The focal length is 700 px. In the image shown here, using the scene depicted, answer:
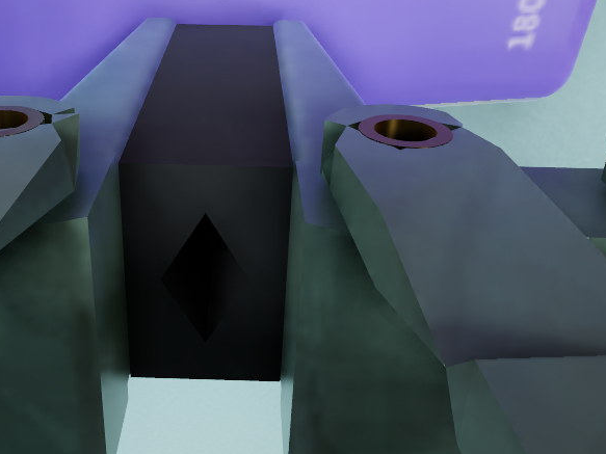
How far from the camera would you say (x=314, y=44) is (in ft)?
0.279

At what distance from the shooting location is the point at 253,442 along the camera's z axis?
0.779ft

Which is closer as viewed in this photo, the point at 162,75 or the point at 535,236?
the point at 535,236

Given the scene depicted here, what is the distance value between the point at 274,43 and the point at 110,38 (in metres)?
0.026

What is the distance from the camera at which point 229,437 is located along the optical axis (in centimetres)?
23.6

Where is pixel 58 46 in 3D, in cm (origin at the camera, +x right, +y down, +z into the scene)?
(-3.5, -2.6, 9.7)

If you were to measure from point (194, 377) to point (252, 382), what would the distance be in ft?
0.545

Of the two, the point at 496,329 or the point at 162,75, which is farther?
the point at 162,75

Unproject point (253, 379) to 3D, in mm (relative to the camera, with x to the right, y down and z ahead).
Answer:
(-5, 14, 64)

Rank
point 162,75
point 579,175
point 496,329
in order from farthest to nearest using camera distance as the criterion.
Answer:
point 162,75 > point 579,175 > point 496,329

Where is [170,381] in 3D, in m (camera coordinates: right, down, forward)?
(-0.042, 0.049, 0.224)

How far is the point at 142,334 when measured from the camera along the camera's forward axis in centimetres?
6.1

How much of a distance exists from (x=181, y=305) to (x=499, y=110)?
147 millimetres

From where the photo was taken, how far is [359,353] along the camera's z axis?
0.157 ft

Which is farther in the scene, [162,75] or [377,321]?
[162,75]

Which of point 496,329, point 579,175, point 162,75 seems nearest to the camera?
point 496,329

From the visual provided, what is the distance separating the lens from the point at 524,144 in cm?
19.3

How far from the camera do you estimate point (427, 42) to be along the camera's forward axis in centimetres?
10.9

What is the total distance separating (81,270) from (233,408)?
0.639ft

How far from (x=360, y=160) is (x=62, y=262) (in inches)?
0.77

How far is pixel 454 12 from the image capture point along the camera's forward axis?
0.351 ft

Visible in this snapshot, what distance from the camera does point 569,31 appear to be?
0.364ft
